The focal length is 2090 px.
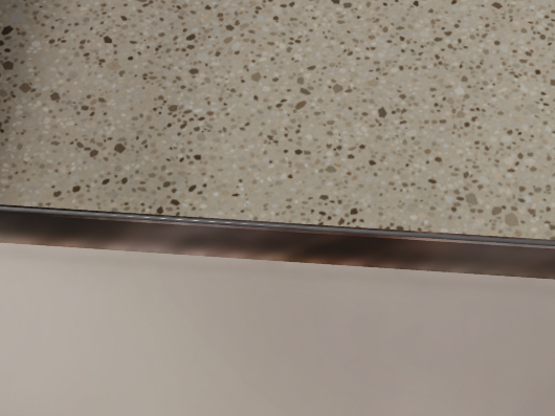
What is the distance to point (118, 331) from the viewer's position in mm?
900

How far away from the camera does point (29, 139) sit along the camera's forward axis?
81.54 inches

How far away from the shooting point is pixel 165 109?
82.63 inches

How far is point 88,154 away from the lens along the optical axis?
205.9cm

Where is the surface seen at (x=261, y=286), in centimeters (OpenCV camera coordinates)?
(-0.7, 3.4, 91.7)

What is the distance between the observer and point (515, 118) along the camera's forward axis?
209.2 cm

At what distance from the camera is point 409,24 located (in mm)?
2178

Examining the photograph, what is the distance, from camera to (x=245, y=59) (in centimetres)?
214.5

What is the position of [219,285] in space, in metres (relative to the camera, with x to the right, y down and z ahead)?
(-0.025, 0.034, 0.917)

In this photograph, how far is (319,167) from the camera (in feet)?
6.72

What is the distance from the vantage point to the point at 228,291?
0.92m

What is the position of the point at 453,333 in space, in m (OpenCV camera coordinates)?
(0.075, 0.054, 0.901)

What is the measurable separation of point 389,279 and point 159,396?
0.385ft
